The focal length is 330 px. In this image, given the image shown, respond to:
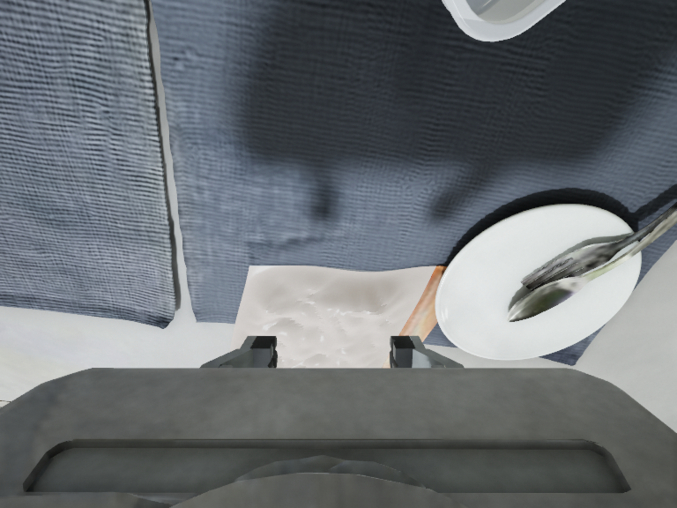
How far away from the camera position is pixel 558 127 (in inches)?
7.41

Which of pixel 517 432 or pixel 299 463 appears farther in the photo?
pixel 517 432

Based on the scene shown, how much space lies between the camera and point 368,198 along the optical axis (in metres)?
0.21

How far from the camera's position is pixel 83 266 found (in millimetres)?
242

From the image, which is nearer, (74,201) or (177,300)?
(74,201)

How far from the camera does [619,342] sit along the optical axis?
0.936 feet

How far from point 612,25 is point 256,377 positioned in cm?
23.0

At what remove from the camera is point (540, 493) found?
73 mm

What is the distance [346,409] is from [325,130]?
0.487 feet

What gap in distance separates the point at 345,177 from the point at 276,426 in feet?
0.49

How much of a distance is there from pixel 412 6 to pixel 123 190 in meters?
0.20

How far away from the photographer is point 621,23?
162 millimetres

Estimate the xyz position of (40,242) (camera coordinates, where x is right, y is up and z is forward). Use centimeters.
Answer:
(-20.8, 0.8, 23.1)

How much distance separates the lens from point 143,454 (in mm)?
87

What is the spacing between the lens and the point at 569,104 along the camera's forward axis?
182 mm

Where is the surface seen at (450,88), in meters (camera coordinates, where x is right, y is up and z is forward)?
(0.060, 0.089, 0.178)

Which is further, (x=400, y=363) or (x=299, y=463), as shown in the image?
(x=400, y=363)

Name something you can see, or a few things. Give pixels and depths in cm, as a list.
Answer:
- silver spoon (558,293): 23.9 cm
- fork (589,253): 22.1 cm
